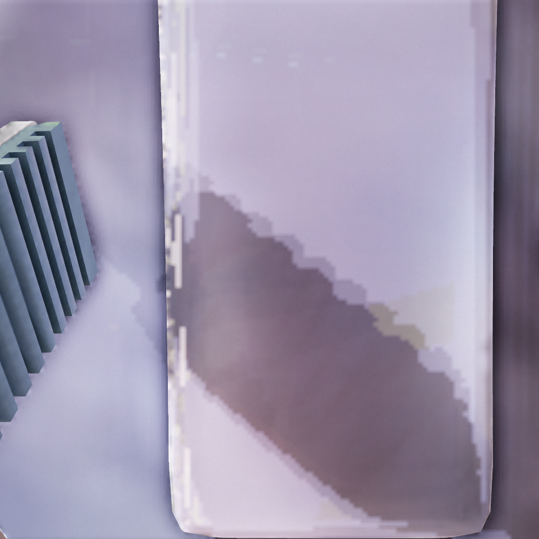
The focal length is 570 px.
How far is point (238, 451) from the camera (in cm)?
9.1
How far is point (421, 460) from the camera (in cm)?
9.0
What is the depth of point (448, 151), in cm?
8.8
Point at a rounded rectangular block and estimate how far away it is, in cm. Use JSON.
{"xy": [352, 169], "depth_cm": 8.9}
